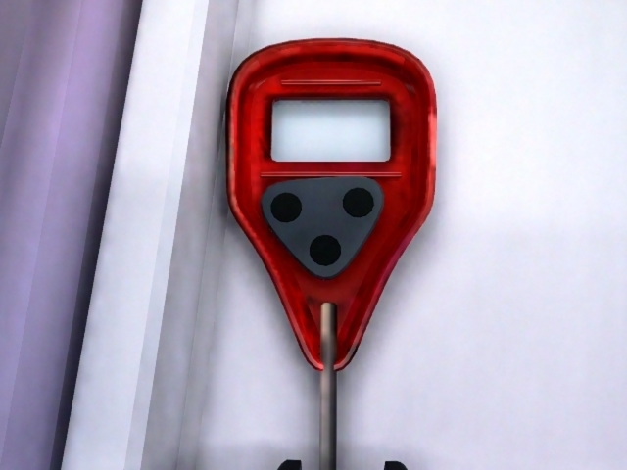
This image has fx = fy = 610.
**Question:** Distance, the red thermometer shell at pixel (x=388, y=110) to the grey triangular keypad at pixel (x=313, y=233)? Give it in centimetres.
**Answer:** 3.3 cm

**Question:** Range to the grey triangular keypad at pixel (x=313, y=233)? Give it in centimetres.
**Answer:** 12.5 cm

**Question:** Distance of point (x=398, y=343) relative to point (x=336, y=350)? Give it in centimetres.
**Answer:** 1.4 cm

**Question:** Depth of the red thermometer shell at pixel (x=388, y=110) from the viewer? Give it in centimetres.
**Answer:** 13.4 cm

**Question:** What's the z-distance of point (x=561, y=156) from the camera? Give it in centimetres.
**Answer:** 13.3 cm

**Question:** How far does point (x=336, y=350) lie from the point of view of this shot? Give it in centimetres.
**Answer:** 11.8 cm

**Question:** Camera distance of point (x=497, y=60)? Give it in centimetres.
**Answer:** 13.8 cm

**Question:** What's the distance from my viewpoint to point (x=336, y=235)? Give it in centimetres.
**Answer:** 12.5 cm

